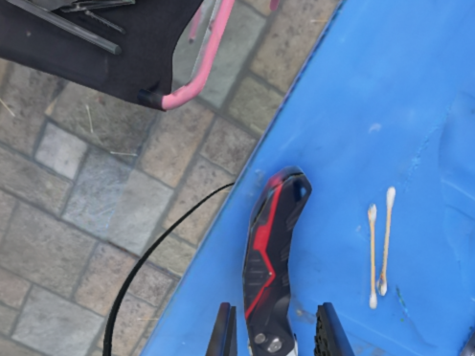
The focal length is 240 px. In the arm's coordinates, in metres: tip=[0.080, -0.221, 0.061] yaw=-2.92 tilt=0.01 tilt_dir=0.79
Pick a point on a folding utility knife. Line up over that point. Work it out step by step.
Folding utility knife: at (293, 184)
Spot straight below the gripper: (273, 285)
Offset right in the image: about 0.008 m
Offset up in the image: about 0.056 m
Image right, in the arm's axes = (cos(yaw), sin(yaw)) = (cos(-2.92), sin(-2.92)) = (-0.976, -0.220)
Image up, in the arm's axes = (-sin(yaw), cos(yaw)) = (0.220, -0.976)
Move = offset right * image right + offset up * image up = 0.008 * (-0.976, -0.220) + 0.056 * (0.220, -0.976) = (0.005, -0.056) m
Target = tip + move = (0.080, -0.221) + (0.005, -0.056) = (0.085, -0.277) m
Distance to move = sqrt(0.005^2 + (-0.056)^2) = 0.056 m
Already lined up (within 0.02 m)? 0.056 >= 0.02, so no
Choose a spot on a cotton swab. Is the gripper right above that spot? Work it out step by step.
Cotton swab: at (391, 189)
Spot straight below the gripper: (273, 285)
Offset right in the image: about 0.065 m
Offset up in the image: about 0.048 m
Image right, in the arm's axes = (cos(yaw), sin(yaw)) = (cos(-2.92), sin(-2.92)) = (-0.976, -0.220)
Image up, in the arm's axes = (-sin(yaw), cos(yaw)) = (0.220, -0.976)
Move = offset right * image right + offset up * image up = 0.065 * (-0.976, -0.220) + 0.048 * (0.220, -0.976) = (-0.053, -0.061) m
Target = tip + move = (0.080, -0.221) + (-0.053, -0.061) = (0.027, -0.282) m
Distance to move = sqrt((-0.053)^2 + (-0.061)^2) = 0.081 m
Lined up (within 0.02 m)? 0.081 >= 0.02, so no
